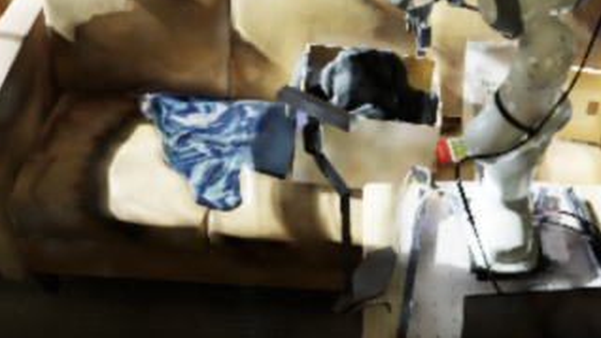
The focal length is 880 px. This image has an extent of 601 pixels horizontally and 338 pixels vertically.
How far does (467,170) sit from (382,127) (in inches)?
14.52

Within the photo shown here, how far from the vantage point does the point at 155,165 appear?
2.62 metres

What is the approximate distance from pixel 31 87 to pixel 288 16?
2.590ft

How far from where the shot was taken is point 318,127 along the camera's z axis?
1.75 metres

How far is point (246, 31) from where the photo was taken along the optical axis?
104.82 inches

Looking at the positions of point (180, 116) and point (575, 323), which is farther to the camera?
point (180, 116)

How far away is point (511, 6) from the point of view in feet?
5.00

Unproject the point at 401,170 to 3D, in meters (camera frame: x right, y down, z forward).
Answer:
(0.283, 0.005, 2.461)

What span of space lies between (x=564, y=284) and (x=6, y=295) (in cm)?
182.8

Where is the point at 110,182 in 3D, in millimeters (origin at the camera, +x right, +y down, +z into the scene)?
(-535, 35, 2584)

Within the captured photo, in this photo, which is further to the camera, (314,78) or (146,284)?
(146,284)

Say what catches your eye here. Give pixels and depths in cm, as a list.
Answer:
- blue patterned shorts (212,155): 264.6 cm

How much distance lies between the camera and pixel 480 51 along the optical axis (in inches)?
100.61

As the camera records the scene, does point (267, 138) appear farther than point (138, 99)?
No

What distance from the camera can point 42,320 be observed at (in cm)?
290.1

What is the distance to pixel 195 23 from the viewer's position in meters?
2.67

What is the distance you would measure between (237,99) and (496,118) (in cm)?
122.7

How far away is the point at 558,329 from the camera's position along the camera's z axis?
1659mm
